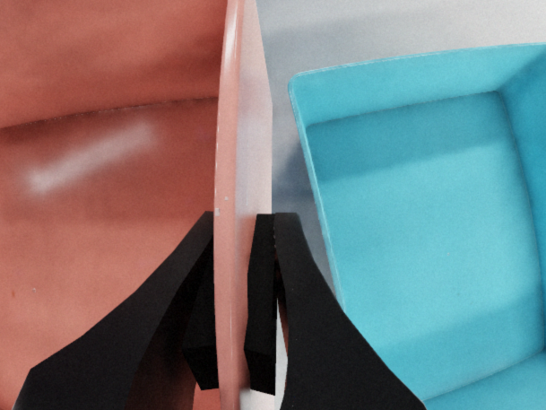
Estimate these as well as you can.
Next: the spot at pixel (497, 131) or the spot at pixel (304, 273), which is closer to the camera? The spot at pixel (304, 273).
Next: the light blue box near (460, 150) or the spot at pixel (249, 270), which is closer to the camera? The spot at pixel (249, 270).
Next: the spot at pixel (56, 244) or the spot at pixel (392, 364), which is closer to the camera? The spot at pixel (56, 244).
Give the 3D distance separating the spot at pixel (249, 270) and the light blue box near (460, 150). About 0.290 m.
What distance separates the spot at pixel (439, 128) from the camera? About 0.291 m.
